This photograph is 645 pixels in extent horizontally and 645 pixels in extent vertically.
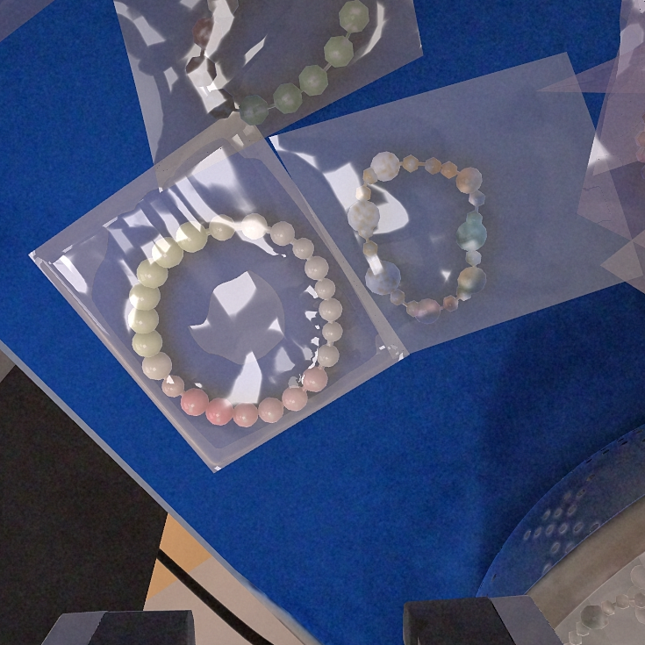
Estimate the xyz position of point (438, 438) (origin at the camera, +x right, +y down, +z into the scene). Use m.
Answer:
(0.038, 0.038, 0.237)

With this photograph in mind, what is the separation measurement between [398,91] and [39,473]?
31.2cm

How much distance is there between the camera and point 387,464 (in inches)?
9.44

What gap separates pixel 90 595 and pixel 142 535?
0.073 m

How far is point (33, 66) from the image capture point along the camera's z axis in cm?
19.1

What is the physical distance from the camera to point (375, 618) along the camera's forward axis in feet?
0.863

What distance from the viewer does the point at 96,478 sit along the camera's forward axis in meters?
0.447

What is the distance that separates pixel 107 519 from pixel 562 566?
0.330 meters

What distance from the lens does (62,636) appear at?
0.076m

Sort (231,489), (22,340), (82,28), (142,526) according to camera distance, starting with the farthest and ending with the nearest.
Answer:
(142,526) > (231,489) > (22,340) > (82,28)

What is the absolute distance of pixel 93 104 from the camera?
0.640 ft

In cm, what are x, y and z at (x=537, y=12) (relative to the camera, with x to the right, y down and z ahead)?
(5.7, -8.2, 19.2)

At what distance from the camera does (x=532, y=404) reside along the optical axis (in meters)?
0.234

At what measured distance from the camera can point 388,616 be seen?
0.263 metres

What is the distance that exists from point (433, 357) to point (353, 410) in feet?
0.100

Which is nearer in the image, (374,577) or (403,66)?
(403,66)

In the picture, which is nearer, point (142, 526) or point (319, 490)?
point (319, 490)
